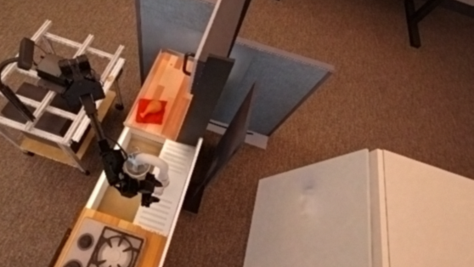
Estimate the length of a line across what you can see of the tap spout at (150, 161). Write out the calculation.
Physical span ~ 10.8 cm
Edge pixels: (138, 154), (168, 173)
Span in the image = sqrt((168 - 138)**2 + (173 - 154)**2) = 36 px
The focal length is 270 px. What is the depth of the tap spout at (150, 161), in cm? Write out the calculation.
Depth = focal length * physical span / span in the image = 270 * 10.8 / 36 = 81.0 cm
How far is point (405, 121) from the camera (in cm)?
195.0
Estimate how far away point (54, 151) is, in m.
1.28
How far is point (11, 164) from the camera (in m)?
1.38
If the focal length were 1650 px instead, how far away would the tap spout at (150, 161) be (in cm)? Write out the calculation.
Depth = focal length * physical span / span in the image = 1650 * 10.8 / 36 = 495.0 cm
